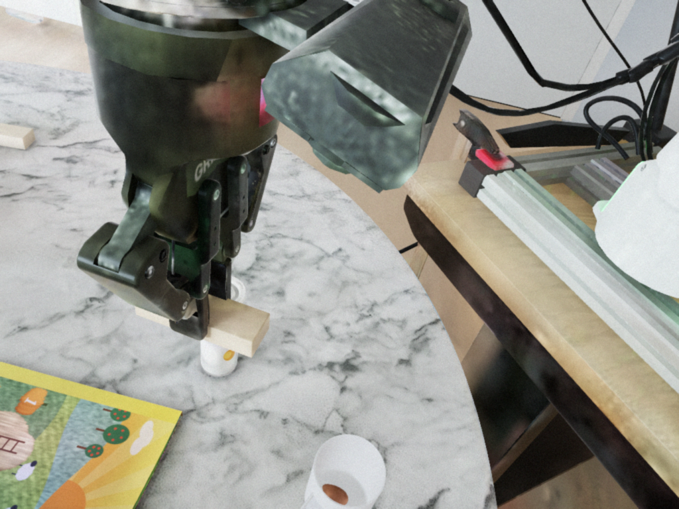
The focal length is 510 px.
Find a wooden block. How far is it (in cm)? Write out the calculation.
Pixel: (248, 326)
Edge pixels: (225, 347), (241, 303)
Apparent size = √((241 - 225)² + (347 - 303)²) = 47 px
Real size ≈ 2.7 cm
Depth = focal length × real size / apparent size = 510 × 2.7 / 47 = 29.3 cm
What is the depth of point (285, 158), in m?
0.654
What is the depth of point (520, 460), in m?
1.112
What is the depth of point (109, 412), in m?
0.355
